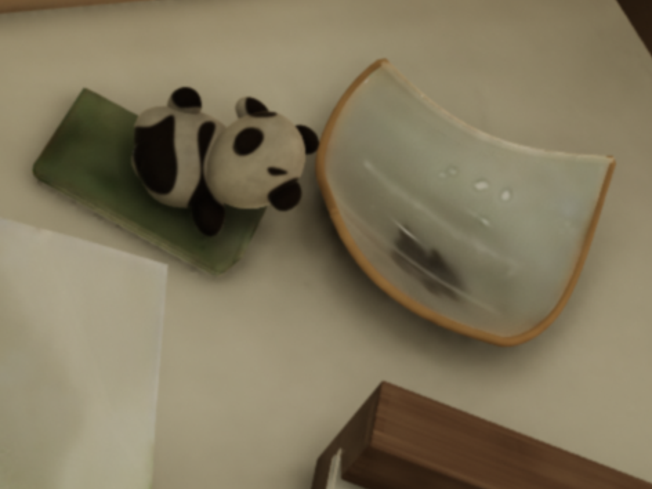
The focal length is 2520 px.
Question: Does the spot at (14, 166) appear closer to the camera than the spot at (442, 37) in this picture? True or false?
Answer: true

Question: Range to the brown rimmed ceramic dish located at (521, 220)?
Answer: 83.2 cm

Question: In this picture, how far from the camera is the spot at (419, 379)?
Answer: 79.4 cm

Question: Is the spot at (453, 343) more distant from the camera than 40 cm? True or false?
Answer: true

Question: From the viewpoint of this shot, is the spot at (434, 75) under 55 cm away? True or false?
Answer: false

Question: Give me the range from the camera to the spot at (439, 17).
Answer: 91.2 cm

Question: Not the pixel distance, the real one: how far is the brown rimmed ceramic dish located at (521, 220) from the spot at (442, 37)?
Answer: 10.1 cm

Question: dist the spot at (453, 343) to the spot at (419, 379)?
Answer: 2.3 cm

